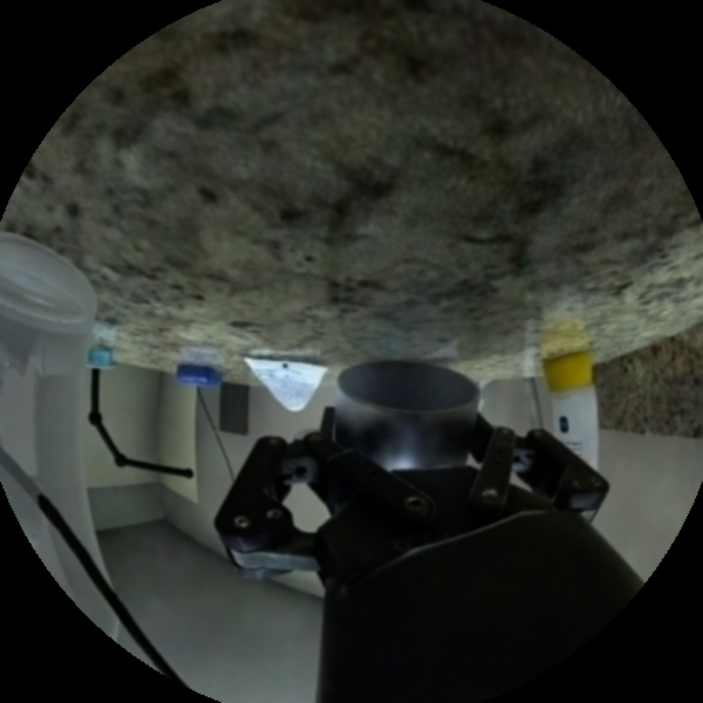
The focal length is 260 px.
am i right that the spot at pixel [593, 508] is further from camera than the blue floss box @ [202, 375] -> no
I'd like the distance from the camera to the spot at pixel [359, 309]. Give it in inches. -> approximately 3.4 in
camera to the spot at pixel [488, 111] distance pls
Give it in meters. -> approximately 0.018 m
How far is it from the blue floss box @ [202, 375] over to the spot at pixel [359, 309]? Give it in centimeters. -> approximately 19.6 cm
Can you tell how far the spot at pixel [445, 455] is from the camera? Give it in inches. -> approximately 4.2 in
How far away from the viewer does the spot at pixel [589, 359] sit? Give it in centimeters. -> approximately 13.1 cm
